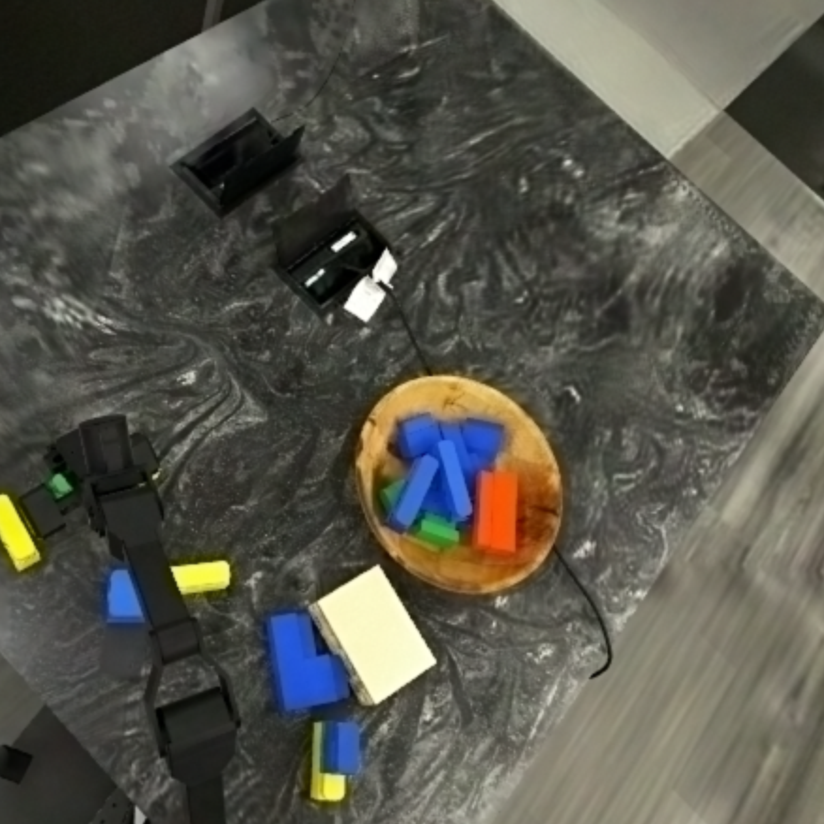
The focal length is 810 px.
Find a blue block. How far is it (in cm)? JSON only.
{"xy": [288, 648], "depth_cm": 114.5}
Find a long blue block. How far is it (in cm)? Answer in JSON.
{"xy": [424, 467], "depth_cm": 126.6}
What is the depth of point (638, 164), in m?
1.794
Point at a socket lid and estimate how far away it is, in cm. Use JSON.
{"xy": [296, 230], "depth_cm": 142.0}
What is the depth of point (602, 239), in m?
1.673
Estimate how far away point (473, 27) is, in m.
1.821
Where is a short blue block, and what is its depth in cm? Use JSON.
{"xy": [328, 668], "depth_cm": 114.9}
